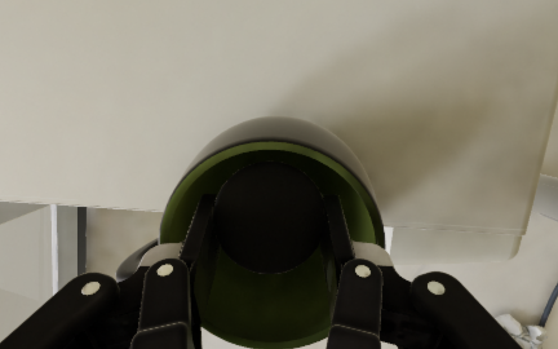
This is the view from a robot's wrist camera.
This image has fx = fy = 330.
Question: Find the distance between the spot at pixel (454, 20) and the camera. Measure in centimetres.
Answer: Roughly 21.2 cm from the viewpoint.

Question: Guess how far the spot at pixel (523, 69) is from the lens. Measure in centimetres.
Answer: Roughly 21.6 cm.

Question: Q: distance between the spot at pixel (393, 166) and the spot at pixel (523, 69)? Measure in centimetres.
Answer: Somewhere around 10.5 cm.

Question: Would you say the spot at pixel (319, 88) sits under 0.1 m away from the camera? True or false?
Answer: false

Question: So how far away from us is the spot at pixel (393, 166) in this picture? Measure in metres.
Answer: Roughly 0.232 m from the viewpoint.

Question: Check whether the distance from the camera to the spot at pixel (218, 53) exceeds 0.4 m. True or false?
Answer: false

